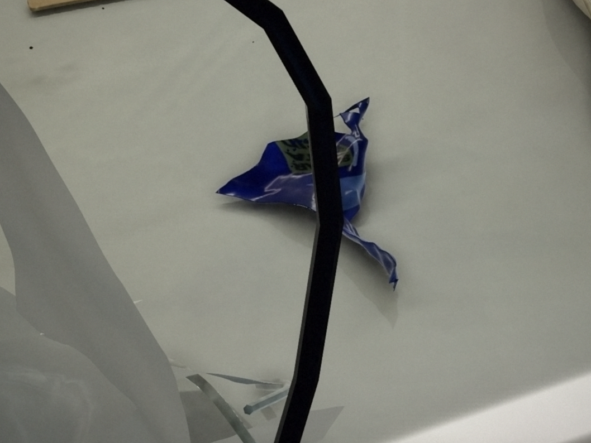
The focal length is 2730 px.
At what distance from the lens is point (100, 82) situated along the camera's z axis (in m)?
0.72

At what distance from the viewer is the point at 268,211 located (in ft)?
2.24

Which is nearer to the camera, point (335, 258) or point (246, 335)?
point (335, 258)

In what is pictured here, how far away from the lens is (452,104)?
0.71 metres

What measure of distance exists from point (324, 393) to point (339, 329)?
21 mm

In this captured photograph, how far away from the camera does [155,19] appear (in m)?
0.74

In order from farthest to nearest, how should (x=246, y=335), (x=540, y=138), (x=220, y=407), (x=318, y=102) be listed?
(x=540, y=138) → (x=246, y=335) → (x=220, y=407) → (x=318, y=102)

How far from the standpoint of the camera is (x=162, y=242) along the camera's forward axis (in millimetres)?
676

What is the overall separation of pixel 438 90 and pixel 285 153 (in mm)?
53

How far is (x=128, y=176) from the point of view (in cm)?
69.5

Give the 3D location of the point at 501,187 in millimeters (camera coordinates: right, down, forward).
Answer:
(52, -9, 686)

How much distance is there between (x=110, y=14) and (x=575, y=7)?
0.13 meters

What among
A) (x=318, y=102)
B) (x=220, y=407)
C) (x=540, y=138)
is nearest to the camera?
(x=318, y=102)

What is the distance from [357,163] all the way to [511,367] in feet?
0.23

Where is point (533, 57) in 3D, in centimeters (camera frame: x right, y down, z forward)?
(6.3, -4.4, 72.3)

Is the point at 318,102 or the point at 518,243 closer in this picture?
the point at 318,102

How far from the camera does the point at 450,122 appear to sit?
2.314 ft

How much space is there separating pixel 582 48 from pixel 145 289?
0.468 feet

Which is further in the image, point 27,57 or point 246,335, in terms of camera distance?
point 27,57

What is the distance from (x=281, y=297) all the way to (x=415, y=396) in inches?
1.83

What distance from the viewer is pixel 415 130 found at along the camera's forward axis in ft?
2.31

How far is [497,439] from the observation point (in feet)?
2.05

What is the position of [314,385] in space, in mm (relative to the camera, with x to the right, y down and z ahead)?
(3, 24, 399)
